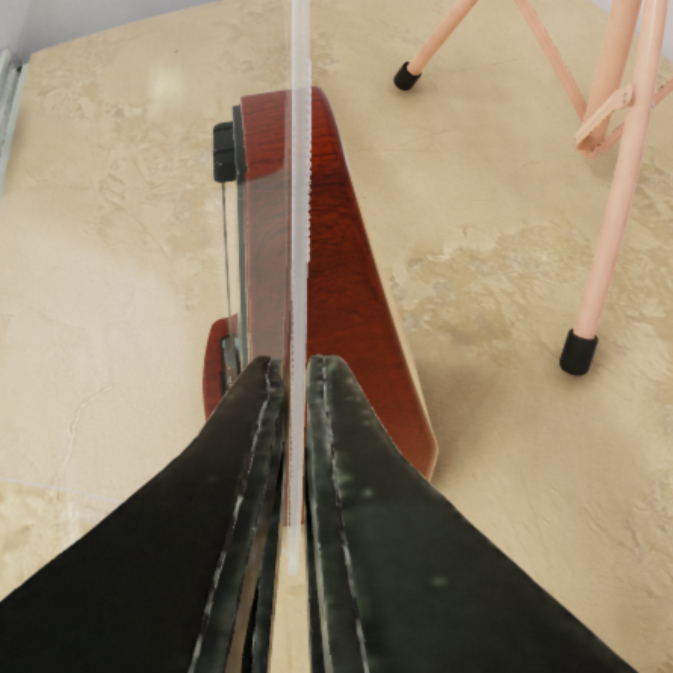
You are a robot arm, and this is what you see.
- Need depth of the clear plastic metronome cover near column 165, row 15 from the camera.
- 79 mm.
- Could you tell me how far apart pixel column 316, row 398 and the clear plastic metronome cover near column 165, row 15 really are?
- 63 mm.
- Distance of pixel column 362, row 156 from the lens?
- 435 mm.
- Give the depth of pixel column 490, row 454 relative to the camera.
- 298 mm.
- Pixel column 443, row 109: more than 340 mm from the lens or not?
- Yes.
